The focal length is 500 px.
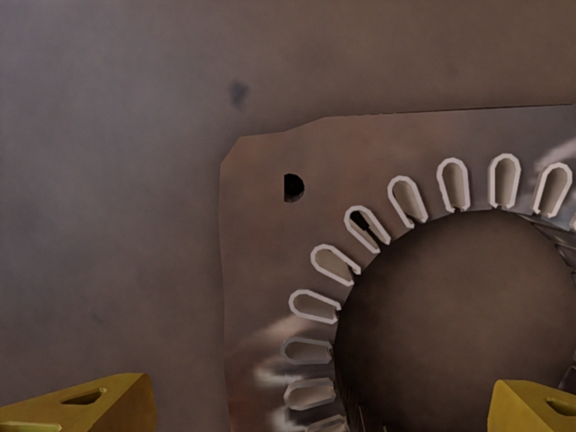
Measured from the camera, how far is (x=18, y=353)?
0.491ft

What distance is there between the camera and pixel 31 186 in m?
0.144

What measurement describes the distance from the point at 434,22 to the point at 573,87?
0.042 metres

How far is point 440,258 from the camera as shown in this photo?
142 millimetres

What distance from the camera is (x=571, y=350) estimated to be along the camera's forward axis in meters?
0.143

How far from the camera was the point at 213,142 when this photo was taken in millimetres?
141

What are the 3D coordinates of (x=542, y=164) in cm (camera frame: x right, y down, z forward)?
(5.8, -1.2, 11.4)

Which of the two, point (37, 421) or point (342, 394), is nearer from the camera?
point (37, 421)

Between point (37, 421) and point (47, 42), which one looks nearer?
point (37, 421)

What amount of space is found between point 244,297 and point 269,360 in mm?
17

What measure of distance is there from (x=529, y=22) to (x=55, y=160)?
0.137 m

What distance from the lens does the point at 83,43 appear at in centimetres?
13.9

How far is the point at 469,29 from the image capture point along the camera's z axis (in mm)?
135

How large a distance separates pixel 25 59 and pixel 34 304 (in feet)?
0.232

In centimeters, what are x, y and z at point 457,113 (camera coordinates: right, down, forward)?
(3.8, -2.3, 11.3)

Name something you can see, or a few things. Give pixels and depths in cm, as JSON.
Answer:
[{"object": "brown stator", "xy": [343, 159], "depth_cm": 11.5}]

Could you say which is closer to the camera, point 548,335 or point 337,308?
point 337,308

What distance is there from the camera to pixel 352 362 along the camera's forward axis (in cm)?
14.6
